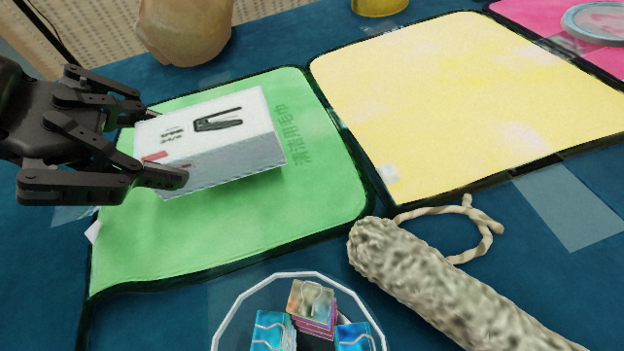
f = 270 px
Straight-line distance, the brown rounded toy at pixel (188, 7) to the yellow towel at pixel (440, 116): 356 millimetres.
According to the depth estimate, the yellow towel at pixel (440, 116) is 318 millimetres from the camera.
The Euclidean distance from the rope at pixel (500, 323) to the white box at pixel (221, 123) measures 244 millimetres.
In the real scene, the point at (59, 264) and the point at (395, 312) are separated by 327 millimetres, point to point.
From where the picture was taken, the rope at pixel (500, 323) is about 162 millimetres away.
